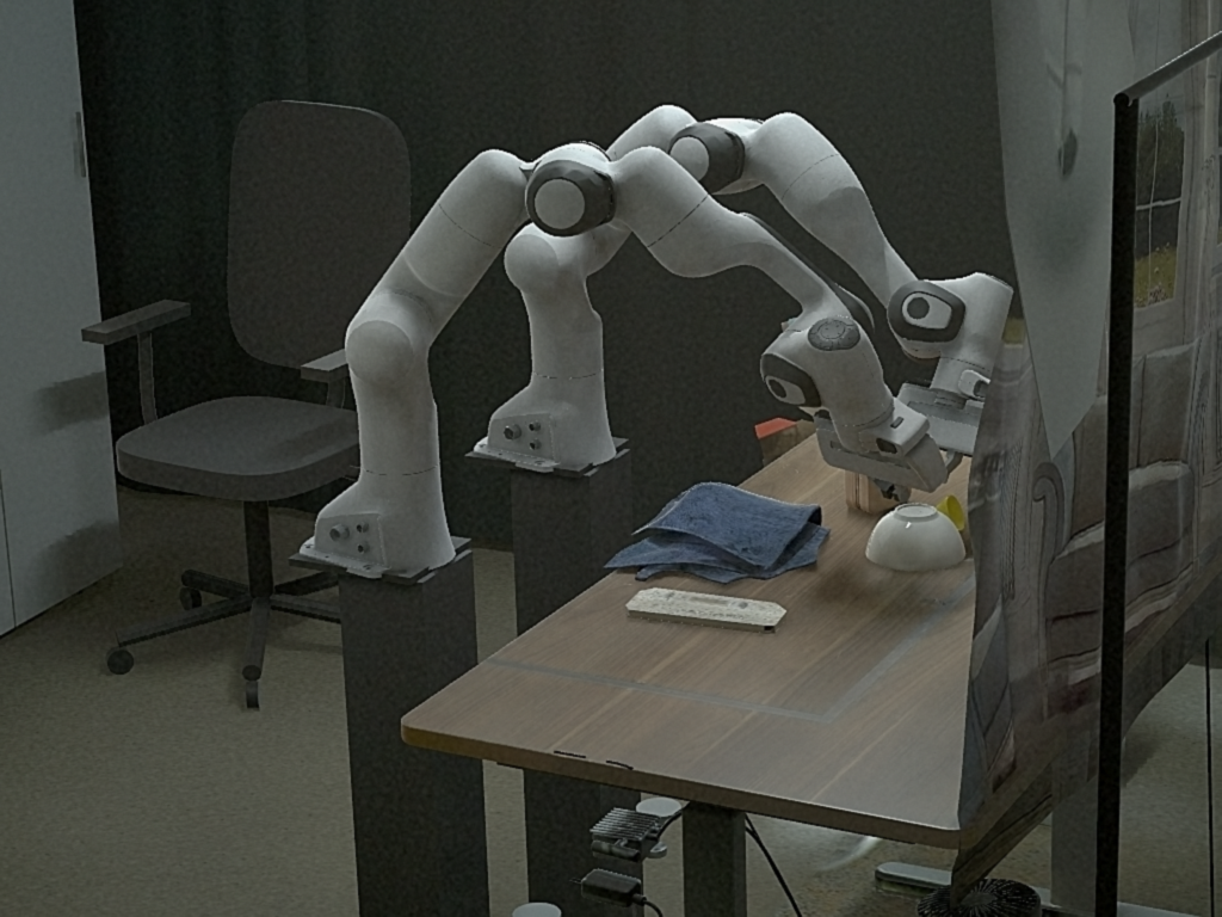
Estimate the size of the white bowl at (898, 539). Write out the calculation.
Actual size ≈ 12.7 cm
Edge pixels: (870, 537), (961, 537)
Apparent size = 961 - 870 = 91 px
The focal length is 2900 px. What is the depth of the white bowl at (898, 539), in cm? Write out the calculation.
Depth = focal length * actual size / apparent size = 2900 * 12.7 / 91 = 404.7 cm
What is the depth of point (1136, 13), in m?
3.55
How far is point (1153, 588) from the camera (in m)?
3.82
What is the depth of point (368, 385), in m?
3.95
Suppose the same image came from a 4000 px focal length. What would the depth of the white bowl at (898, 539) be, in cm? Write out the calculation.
Depth = focal length * actual size / apparent size = 4000 * 12.7 / 91 = 558.2 cm
